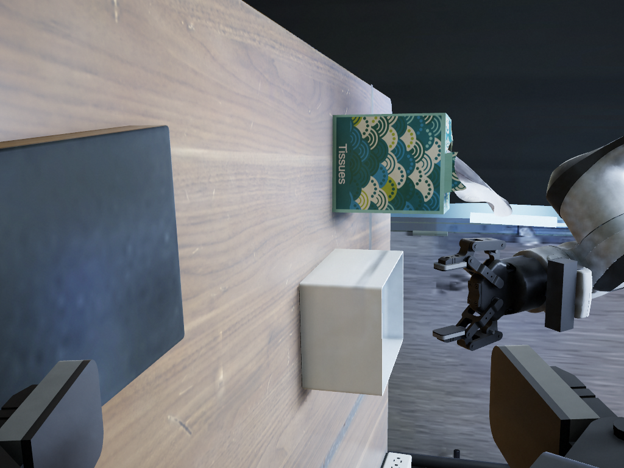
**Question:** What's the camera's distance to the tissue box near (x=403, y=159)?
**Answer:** roughly 74.5cm

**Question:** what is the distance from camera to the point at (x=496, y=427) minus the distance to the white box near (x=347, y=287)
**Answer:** roughly -49.0cm

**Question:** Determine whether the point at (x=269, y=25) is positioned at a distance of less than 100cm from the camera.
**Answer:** yep

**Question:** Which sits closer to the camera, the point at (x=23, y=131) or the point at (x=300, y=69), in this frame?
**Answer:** the point at (x=23, y=131)

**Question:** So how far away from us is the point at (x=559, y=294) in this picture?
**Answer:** roughly 84.7cm

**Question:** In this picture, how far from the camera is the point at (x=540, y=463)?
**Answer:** roughly 8.5cm

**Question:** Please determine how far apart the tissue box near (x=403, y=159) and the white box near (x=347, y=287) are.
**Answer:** roughly 18.6cm

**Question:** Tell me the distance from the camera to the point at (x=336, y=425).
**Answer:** roughly 83.4cm

